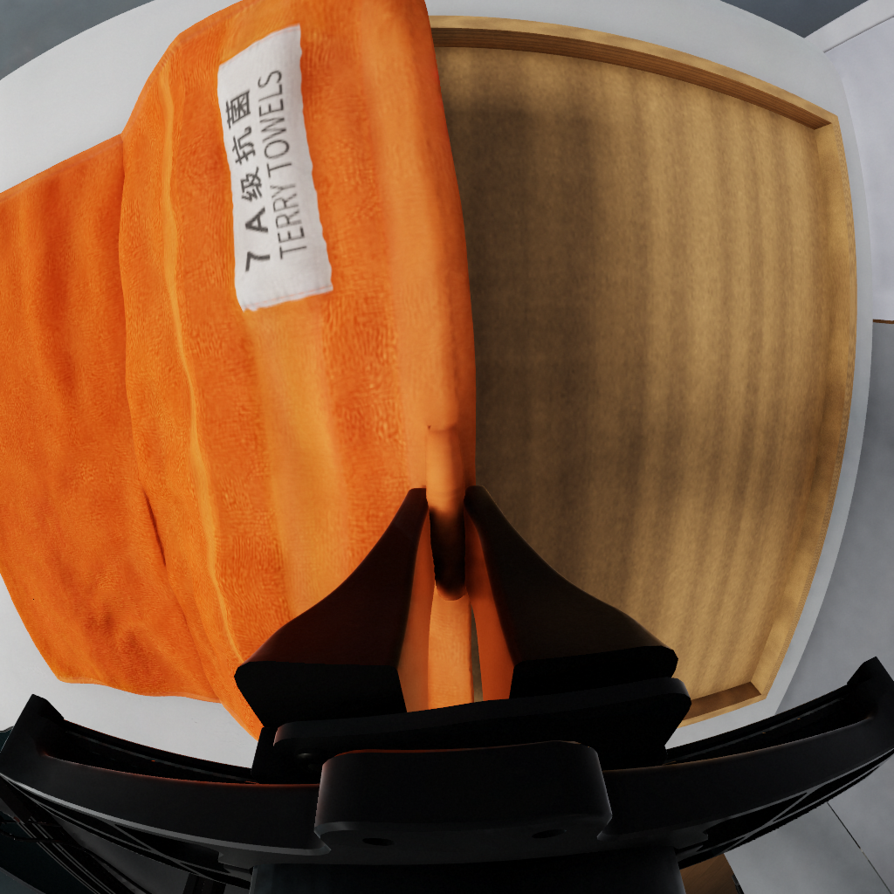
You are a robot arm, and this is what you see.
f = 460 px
the wooden tray wall at (771, 657) left-right offset from the fingertips: right: 9 in
Wrist camera up/down from the tool axis toward the wooden tray wall at (771, 657): down
measured depth of the wooden tray wall at (771, 657): 10 in
